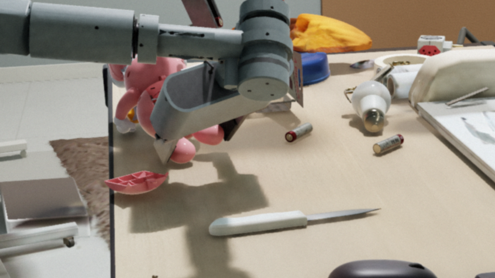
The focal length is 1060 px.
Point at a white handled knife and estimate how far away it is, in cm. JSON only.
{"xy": [286, 218], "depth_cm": 111.8}
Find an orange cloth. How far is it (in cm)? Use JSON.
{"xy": [338, 37], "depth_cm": 170.6}
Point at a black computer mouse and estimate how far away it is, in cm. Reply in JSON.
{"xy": [384, 275], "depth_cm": 94.6}
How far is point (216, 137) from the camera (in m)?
1.329
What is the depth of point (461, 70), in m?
1.483
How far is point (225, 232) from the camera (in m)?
1.102
